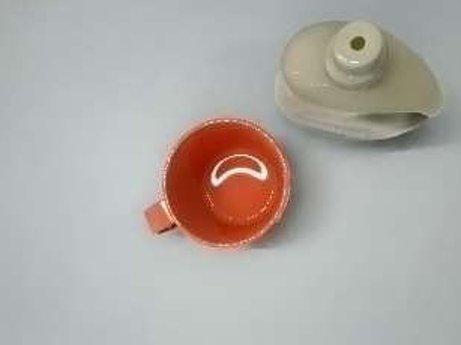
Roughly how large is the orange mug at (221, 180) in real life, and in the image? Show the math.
Actual span: about 5.8 cm
Edge pixels: (208, 245), (234, 118)
Span in the image = sqrt((234 - 208)^2 + (245 - 118)^2) = 130 px
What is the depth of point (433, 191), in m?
0.192
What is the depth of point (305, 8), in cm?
20.7
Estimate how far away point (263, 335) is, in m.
0.222
